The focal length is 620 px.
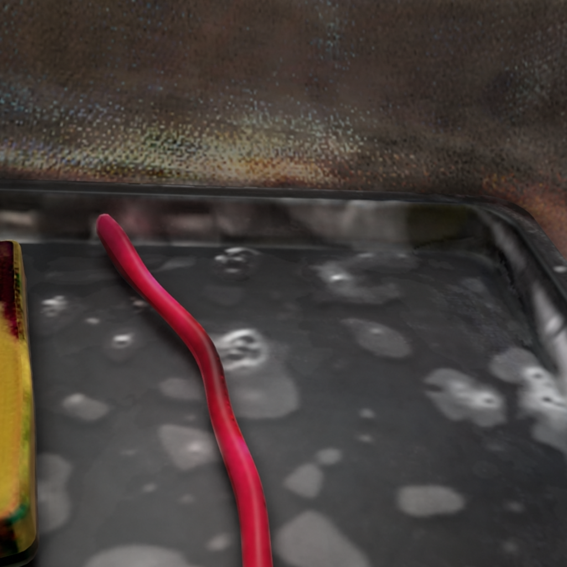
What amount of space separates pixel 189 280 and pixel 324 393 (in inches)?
2.91

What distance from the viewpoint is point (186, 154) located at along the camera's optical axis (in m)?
0.281

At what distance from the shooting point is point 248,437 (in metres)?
0.178

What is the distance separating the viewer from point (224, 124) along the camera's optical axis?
0.279 meters

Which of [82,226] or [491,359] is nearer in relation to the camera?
[491,359]

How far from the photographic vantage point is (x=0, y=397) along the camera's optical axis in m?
0.156

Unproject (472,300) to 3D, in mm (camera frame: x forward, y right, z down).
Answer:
(239, 72, 7)

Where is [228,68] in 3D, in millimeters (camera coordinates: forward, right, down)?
(268, -23, -92)

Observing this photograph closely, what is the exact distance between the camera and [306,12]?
0.259 meters

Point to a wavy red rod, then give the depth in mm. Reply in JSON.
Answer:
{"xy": [215, 390], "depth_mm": 177}

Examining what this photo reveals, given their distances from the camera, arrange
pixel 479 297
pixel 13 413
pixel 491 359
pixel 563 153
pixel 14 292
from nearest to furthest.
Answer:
pixel 13 413 → pixel 14 292 → pixel 491 359 → pixel 479 297 → pixel 563 153

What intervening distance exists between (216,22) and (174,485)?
18.7 centimetres

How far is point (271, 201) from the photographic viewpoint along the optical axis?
25.4 centimetres

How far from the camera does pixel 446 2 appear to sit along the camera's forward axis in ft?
0.838

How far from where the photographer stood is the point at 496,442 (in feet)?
0.602

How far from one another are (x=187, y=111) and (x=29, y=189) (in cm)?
7.6

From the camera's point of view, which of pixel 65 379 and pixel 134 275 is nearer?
pixel 65 379

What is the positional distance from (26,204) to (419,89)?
6.74 inches
